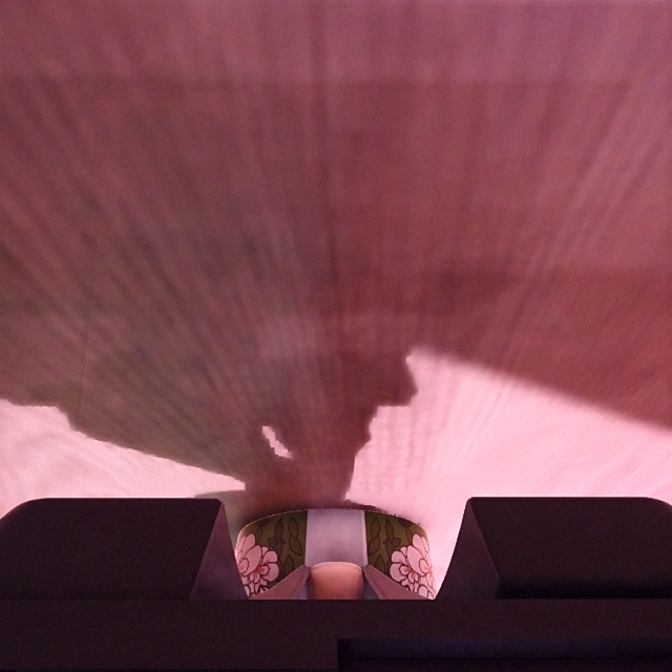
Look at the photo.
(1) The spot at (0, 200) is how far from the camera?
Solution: ~71 mm.
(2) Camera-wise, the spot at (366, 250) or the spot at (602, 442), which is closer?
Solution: The spot at (366, 250).
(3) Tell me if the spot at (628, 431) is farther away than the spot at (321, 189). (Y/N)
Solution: Y.
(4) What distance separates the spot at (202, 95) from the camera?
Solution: ~59 mm.
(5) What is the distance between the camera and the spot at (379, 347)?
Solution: ~100 mm.
